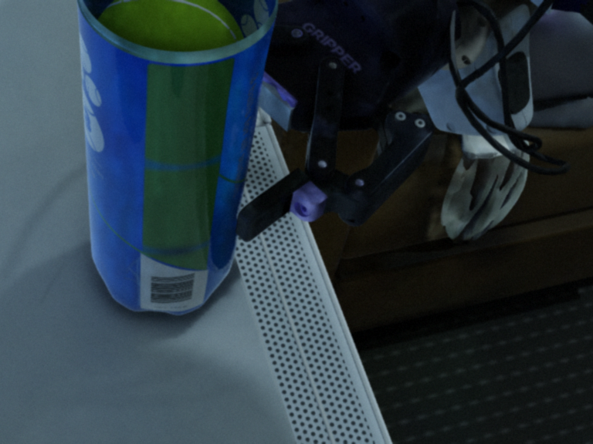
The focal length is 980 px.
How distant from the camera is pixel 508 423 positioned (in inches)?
54.00

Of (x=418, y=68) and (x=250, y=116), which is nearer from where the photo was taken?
(x=250, y=116)

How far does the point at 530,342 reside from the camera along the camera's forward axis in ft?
4.76

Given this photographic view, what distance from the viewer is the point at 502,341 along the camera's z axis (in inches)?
56.88

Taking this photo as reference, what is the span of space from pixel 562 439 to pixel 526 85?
951 millimetres

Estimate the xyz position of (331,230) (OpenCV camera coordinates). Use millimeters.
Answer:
(38, 10, 1070)

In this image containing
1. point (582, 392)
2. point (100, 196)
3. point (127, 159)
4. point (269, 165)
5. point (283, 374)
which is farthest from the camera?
point (582, 392)

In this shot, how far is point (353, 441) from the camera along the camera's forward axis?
0.68 m

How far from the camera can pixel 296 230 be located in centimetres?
76.8

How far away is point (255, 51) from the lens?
14.48 inches

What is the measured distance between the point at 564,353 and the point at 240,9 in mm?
1152

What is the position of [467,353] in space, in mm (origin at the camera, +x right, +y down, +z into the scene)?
(250, 192, 1425)

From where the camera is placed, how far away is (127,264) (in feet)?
1.54

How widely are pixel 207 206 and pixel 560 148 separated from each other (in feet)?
2.45

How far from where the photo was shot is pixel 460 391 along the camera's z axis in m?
1.39

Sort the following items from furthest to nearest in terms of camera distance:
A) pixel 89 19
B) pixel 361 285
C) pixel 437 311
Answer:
pixel 437 311, pixel 361 285, pixel 89 19

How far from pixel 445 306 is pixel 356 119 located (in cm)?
86.5

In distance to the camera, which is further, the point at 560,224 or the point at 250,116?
the point at 560,224

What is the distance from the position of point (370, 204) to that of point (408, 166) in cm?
3.1

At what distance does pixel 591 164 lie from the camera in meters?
1.15

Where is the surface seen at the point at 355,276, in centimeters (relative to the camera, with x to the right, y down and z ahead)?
(7.0, 6.4, 115.8)

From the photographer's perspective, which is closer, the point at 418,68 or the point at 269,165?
the point at 418,68

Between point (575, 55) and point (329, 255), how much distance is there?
0.35 metres
